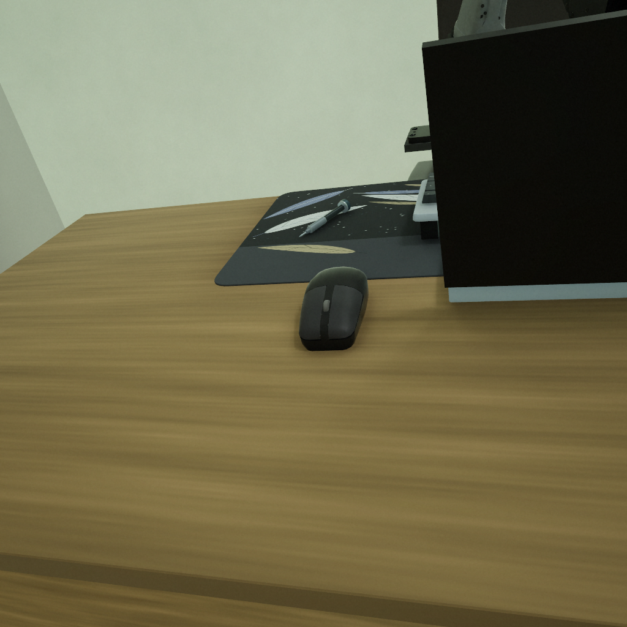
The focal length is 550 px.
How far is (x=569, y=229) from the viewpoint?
427mm

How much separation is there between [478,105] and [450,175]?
58 mm

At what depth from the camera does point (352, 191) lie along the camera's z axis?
0.834 metres

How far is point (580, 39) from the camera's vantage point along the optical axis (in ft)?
1.057

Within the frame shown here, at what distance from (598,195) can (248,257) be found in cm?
41.5

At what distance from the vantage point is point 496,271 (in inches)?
18.68

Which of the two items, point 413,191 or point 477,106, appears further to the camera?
point 413,191

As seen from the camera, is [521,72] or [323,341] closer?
[521,72]

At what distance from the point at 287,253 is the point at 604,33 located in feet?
1.406

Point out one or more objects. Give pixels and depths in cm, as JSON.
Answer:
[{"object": "screwdriver", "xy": [345, 207], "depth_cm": 75.7}, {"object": "computer mouse", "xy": [328, 329], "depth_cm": 49.0}]

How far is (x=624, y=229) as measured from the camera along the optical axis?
41.8cm

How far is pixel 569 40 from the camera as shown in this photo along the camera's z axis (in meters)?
0.324

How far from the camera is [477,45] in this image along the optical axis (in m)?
0.335

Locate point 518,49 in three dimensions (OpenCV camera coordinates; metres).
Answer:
(0.124, -0.160, 0.333)

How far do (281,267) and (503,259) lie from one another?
10.87 inches

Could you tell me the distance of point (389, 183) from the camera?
832 millimetres

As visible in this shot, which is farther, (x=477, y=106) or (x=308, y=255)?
(x=308, y=255)

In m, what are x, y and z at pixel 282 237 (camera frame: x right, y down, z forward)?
(-0.041, -0.100, 0.731)
